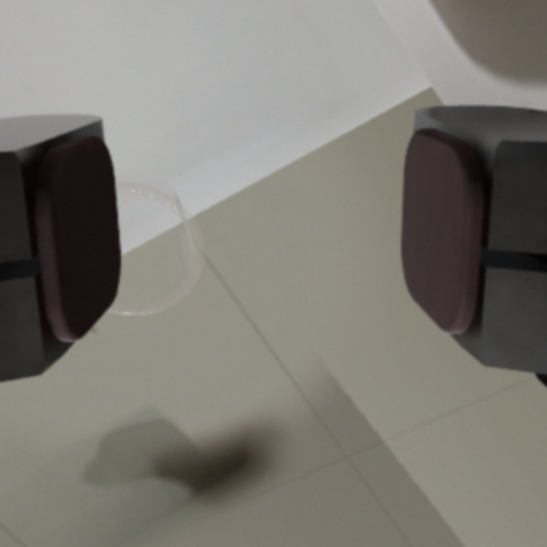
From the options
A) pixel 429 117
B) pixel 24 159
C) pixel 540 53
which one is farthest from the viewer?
pixel 540 53

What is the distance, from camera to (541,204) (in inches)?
4.23

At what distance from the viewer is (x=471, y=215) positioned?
11.3cm

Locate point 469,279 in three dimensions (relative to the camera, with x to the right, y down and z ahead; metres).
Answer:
(0.028, 0.001, 0.115)

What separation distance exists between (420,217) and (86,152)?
2.18 inches

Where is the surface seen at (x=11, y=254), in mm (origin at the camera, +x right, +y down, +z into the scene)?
(-36, -3, 110)

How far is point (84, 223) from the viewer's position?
125 millimetres

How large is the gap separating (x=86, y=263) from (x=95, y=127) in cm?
2.6

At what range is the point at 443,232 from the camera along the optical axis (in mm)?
122

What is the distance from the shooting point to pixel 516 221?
10.9 cm

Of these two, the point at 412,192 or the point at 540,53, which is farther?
the point at 540,53

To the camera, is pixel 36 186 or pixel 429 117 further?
pixel 429 117

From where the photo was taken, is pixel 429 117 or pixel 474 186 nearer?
pixel 474 186

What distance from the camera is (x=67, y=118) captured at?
0.468ft

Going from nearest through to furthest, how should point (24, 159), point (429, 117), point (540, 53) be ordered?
1. point (24, 159)
2. point (429, 117)
3. point (540, 53)

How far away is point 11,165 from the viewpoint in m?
0.11

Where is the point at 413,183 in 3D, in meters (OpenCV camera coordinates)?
(0.024, -0.015, 0.136)

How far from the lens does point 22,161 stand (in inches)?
4.25

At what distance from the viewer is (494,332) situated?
0.377 ft

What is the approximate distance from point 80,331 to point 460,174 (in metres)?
0.06
